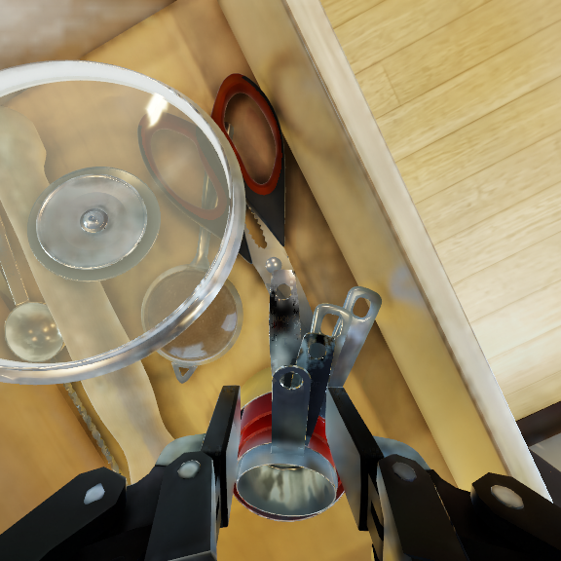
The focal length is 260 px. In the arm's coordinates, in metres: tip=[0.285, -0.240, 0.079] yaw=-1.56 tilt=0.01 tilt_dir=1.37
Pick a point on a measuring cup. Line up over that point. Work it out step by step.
Measuring cup: pixel (274, 470)
Going straight down, the gripper lands at: (280, 391)
Error right in the picture ≈ -0.002 m
Error up in the picture ≈ -0.086 m
Picture right, in the arm's axes = (cos(yaw), sin(yaw)) = (cos(-1.56), sin(-1.56)) = (0.011, -1.000)
Picture up, in the arm's axes = (-sin(yaw), cos(yaw)) = (1.000, 0.011)
Move = error right × picture right + error up × picture up = -0.002 × (0.011, -1.000) + (-0.086) × (1.000, 0.011) = (-0.086, 0.001) m
Goal = tip + move = (0.285, -0.240) + (-0.086, 0.001) = (0.199, -0.239) m
Length of the move = √((-0.086)² + 0.001²) = 0.086 m
Lined up to begin with (within 0.02 m)? 0.086 ≥ 0.02, so no
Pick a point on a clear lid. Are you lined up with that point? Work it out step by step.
Clear lid: pixel (87, 176)
Going straight down, the gripper lands at: (280, 391)
Error right in the picture ≈ -0.112 m
Error up in the picture ≈ 0.109 m
Picture right, in the arm's axes = (cos(yaw), sin(yaw)) = (cos(-1.56), sin(-1.56)) = (0.011, -1.000)
Picture up, in the arm's axes = (-sin(yaw), cos(yaw)) = (1.000, 0.011)
Move = error right × picture right + error up × picture up = -0.112 × (0.011, -1.000) + 0.109 × (1.000, 0.011) = (0.108, 0.113) m
Goal = tip + move = (0.285, -0.240) + (0.108, 0.113) = (0.393, -0.127) m
Length of the move = √(0.108² + 0.113²) = 0.156 m
Lined up (within 0.02 m)? 0.156 ≥ 0.02, so no
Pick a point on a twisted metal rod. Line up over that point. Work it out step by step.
Twisted metal rod: pixel (77, 404)
Going straight down, the gripper lands at: (280, 391)
Error right in the picture ≈ -0.153 m
Error up in the picture ≈ -0.051 m
Picture right, in the arm's axes = (cos(yaw), sin(yaw)) = (cos(-1.56), sin(-1.56)) = (0.011, -1.000)
Picture up, in the arm's axes = (-sin(yaw), cos(yaw)) = (1.000, 0.011)
Move = error right × picture right + error up × picture up = -0.153 × (0.011, -1.000) + (-0.051) × (1.000, 0.011) = (-0.053, 0.152) m
Goal = tip + move = (0.285, -0.240) + (-0.053, 0.152) = (0.232, -0.088) m
Length of the move = √((-0.053)² + 0.152²) = 0.161 m
Lined up to begin with (within 0.02 m)? 0.161 ≥ 0.02, so no
